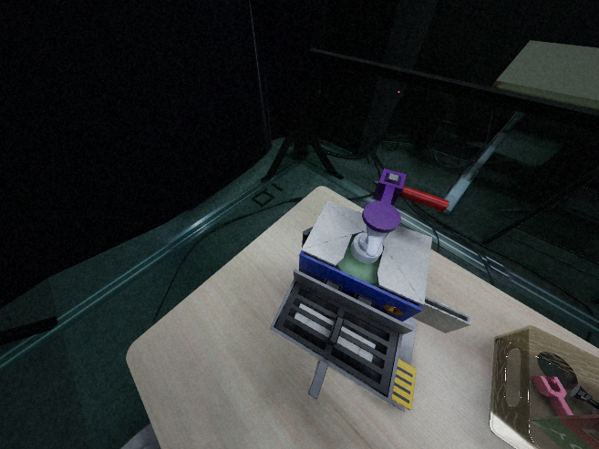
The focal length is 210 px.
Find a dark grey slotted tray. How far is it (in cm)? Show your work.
Pixel: (341, 321)
Endpoints: (330, 361), (355, 311)
Span in the image = sqrt((355 - 330)^2 + (361 - 311)^2) = 56 px
True span: about 6.3 cm
Depth = focal length * true span / span in the image = 210 * 6.3 / 56 = 23.6 cm
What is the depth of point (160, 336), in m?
0.416
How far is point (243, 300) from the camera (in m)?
0.450
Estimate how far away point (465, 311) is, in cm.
41.2
